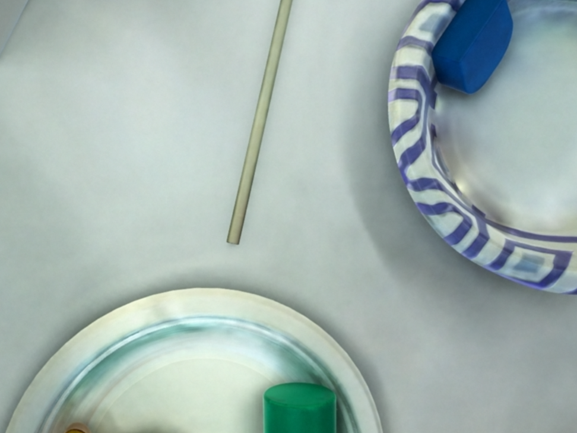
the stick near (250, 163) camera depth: 21.4 cm
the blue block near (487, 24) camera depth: 20.4 cm
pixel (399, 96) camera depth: 20.2 cm
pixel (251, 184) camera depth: 21.4 cm
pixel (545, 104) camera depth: 23.8 cm
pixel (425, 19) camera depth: 20.4 cm
